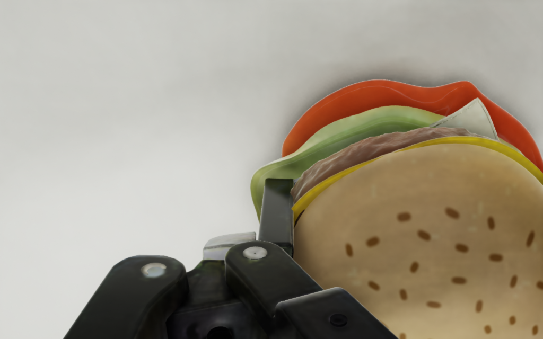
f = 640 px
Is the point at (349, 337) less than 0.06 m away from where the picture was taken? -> no
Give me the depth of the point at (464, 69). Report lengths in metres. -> about 0.175 m
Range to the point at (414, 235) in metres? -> about 0.124 m
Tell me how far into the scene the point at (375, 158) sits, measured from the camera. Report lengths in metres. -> about 0.136 m
